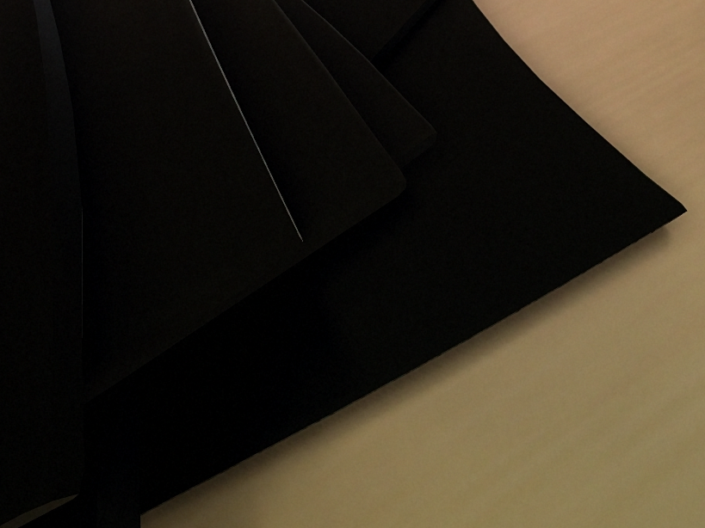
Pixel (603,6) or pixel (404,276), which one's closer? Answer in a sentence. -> Pixel (404,276) is in front.
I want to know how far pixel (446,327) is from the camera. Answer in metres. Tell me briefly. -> 0.068 m, roughly.
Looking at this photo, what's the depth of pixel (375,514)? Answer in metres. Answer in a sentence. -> It's roughly 0.064 m from the lens.
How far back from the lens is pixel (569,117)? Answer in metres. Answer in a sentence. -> It's about 0.082 m away.
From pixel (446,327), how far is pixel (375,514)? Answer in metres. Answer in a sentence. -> The distance is about 0.036 m.
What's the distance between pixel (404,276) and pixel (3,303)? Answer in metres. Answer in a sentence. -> It comes to 0.059 m.
